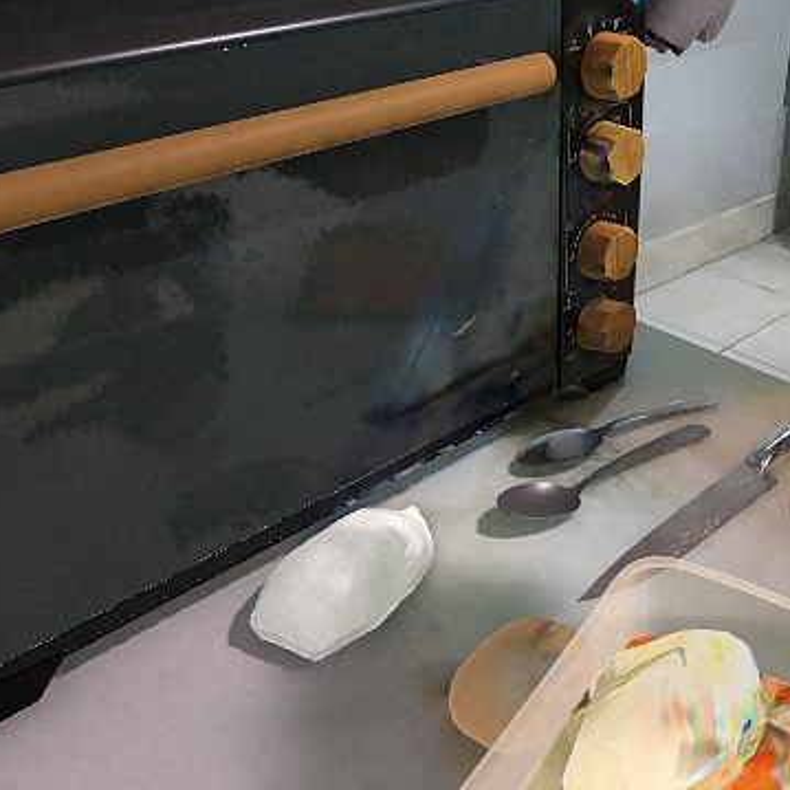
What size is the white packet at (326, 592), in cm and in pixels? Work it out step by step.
Actual span ≈ 12.5 cm
Edges: (260, 635), (429, 528)
Span in the image = sqrt((429 - 260)^2 + (635 - 528)^2) = 200 px
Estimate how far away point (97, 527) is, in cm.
51.7
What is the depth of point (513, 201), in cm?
65.6
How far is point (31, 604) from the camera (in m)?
0.505
